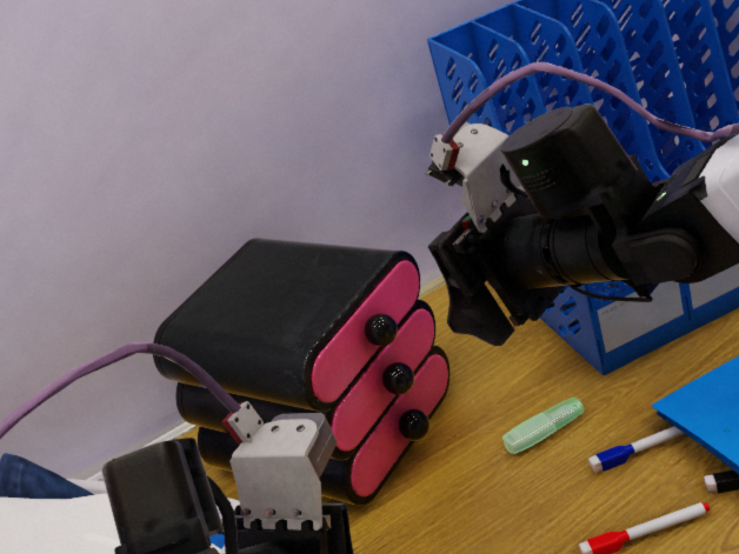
Question: please estimate depth for the dark blue cloth at 45,481
a) 302mm b) 445mm c) 970mm d) 657mm
Answer: c) 970mm

Question: please estimate depth for the blue file rack at 524,22
a) 266mm b) 1112mm c) 130mm d) 544mm
Answer: b) 1112mm

Question: please estimate depth for pixel 343,129
a) 643mm b) 1168mm
Answer: b) 1168mm

Question: please estimate depth for pixel 305,231
a) 667mm b) 2131mm c) 3808mm d) 1193mm
Answer: d) 1193mm

Question: please estimate depth for pixel 38,382
a) 1104mm b) 1744mm
Answer: a) 1104mm

Question: please estimate depth for pixel 308,199
a) 1180mm b) 4718mm c) 2359mm d) 590mm
Answer: a) 1180mm

